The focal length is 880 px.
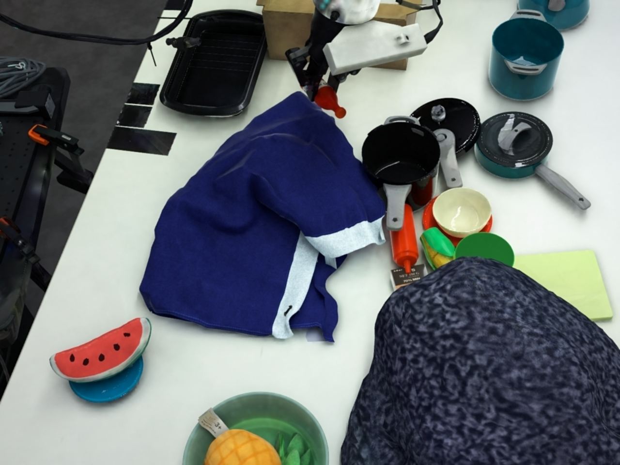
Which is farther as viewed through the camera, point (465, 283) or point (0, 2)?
point (0, 2)

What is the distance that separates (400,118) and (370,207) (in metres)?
0.160

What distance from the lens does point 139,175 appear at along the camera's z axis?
1375mm

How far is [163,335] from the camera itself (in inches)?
47.29

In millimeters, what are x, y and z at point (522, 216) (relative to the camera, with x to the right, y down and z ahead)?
(308, -23, 1272)

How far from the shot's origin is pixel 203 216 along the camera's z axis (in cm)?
125.0

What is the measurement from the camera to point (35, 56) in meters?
2.715

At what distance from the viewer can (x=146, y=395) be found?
3.773 feet

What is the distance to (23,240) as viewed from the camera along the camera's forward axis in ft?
4.321

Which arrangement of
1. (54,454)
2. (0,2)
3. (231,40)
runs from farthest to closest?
1. (0,2)
2. (231,40)
3. (54,454)

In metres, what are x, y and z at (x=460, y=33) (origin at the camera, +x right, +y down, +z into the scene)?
(0.260, -0.342, 1.509)

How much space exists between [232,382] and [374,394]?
20.4 centimetres

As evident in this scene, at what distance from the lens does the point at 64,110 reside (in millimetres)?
1564

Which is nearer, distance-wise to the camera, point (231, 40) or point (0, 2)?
point (231, 40)

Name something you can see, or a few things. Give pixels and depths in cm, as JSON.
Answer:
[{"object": "black pot", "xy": [398, 160], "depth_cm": 134.5}, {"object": "pale yellow bowl", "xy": [460, 214], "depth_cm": 127.7}, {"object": "blue cloth", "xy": [279, 181], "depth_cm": 123.9}, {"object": "red ketchup bottle", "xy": [326, 91], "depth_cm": 126.6}, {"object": "teal pot", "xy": [511, 75], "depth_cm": 136.3}, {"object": "toy watermelon slice", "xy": [75, 365], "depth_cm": 111.6}]

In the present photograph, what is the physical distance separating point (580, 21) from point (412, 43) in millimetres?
499

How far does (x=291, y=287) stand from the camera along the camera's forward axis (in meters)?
1.222

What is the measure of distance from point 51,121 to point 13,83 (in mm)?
111
